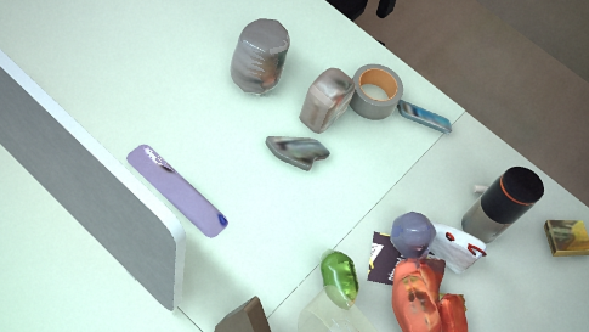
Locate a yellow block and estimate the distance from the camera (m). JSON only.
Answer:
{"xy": [575, 238], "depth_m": 1.187}

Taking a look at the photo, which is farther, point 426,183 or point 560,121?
point 560,121

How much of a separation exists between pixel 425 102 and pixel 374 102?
0.476 feet

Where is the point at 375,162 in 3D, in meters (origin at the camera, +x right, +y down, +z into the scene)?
(0.155, -0.007, 1.222)

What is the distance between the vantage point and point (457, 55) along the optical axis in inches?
95.40

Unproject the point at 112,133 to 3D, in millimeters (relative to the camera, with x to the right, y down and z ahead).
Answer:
(-329, -59, 1152)

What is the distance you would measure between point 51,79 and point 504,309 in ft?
3.005

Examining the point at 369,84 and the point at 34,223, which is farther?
the point at 369,84

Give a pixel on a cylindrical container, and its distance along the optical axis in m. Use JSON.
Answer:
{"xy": [517, 186], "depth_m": 1.034}

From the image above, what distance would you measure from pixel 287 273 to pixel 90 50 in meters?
0.575

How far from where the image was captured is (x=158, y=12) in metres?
1.308

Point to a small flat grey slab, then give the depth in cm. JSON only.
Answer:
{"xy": [315, 151], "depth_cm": 118.8}

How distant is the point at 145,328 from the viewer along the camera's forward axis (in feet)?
3.260

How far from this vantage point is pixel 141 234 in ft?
2.689

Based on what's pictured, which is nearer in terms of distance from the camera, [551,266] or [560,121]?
[551,266]

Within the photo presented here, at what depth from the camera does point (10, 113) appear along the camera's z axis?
90.1 centimetres

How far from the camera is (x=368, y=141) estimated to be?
1.243 m

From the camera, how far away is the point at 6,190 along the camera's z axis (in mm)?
1064

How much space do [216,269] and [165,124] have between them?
29.5 cm

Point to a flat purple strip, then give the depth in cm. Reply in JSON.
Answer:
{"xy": [182, 196], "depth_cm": 110.3}

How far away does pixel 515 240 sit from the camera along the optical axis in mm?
1193
